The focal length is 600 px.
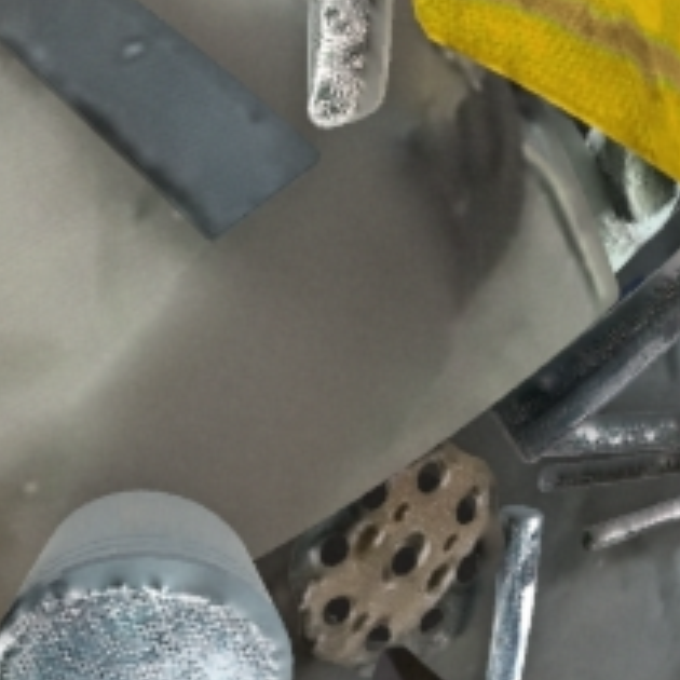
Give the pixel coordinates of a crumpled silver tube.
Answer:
[348,17]

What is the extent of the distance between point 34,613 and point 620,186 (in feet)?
1.047

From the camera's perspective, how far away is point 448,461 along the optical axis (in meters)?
0.309

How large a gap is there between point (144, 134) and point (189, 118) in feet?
0.047

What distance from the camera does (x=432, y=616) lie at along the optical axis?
30.1 cm

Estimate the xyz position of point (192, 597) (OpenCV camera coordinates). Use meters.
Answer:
(-0.025, 0.049, 0.103)

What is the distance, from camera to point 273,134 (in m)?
0.168

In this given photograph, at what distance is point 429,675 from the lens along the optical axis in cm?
9.5

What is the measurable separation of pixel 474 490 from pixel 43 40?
286 mm

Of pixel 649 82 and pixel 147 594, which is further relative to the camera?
pixel 649 82

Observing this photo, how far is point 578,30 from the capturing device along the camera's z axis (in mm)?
139

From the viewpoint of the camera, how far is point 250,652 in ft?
0.352

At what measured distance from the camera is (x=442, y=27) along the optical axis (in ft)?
0.448

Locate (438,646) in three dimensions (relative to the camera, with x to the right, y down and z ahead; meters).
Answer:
(0.064, 0.164, 0.299)

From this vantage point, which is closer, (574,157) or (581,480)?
(574,157)

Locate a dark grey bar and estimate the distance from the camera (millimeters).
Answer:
(50,4), 151 millimeters

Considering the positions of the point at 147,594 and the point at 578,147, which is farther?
the point at 578,147

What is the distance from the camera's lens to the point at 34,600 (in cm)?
9.3
